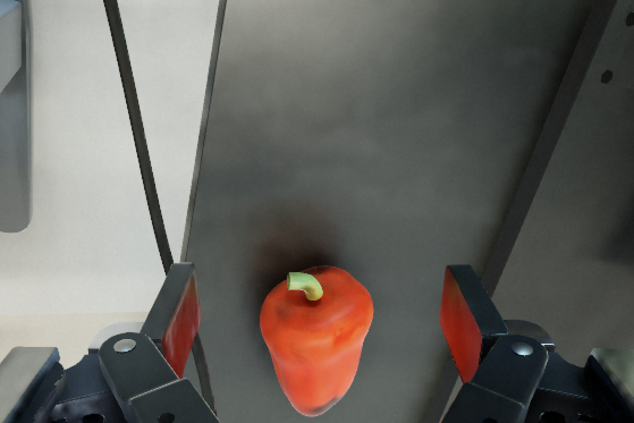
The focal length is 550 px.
> Tell me which way, left or right, the TCP should go for point (348, 247).
right
> fingertips to the red toy pepper under 0.099 m? True or false?
true
> What side-to-side motion aligns the claw with point (299, 312), in m? Use signs: + is right.
-0.008
> How far ahead, along the approach direction, is point (348, 247) from the gripper fingers, in m?
0.087
